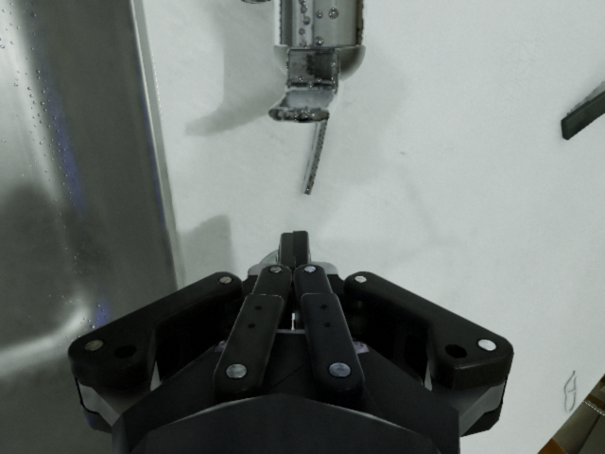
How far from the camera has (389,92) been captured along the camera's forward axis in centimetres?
32.1

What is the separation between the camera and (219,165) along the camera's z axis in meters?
0.266

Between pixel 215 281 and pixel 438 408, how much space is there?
8.3 cm

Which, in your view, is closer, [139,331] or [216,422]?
[216,422]

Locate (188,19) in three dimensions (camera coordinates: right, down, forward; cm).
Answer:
(-6.0, -10.9, 23.1)

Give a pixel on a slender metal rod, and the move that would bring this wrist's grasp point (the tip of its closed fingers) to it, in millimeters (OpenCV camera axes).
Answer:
[319,132], offset (15, -73, 85)

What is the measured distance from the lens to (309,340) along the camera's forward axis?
0.119 meters

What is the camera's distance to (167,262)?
0.951 feet

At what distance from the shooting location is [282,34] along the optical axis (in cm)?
19.2

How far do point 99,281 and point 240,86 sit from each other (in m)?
0.314

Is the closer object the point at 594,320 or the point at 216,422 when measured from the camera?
the point at 216,422

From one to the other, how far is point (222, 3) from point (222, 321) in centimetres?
17.6

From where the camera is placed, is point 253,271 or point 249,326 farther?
point 253,271

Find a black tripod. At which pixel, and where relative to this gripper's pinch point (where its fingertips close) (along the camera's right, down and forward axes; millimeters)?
[579, 117], offset (291, -124, 249)

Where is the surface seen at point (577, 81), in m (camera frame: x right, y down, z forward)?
(0.283, -0.150, 0.454)

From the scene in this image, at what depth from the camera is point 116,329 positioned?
129mm

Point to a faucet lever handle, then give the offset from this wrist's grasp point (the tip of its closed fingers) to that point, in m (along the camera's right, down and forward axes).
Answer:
(316, 87), offset (0.009, -0.071, -0.018)

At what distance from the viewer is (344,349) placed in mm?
114

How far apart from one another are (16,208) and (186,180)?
0.867 feet

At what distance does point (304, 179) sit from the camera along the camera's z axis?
30.4 cm
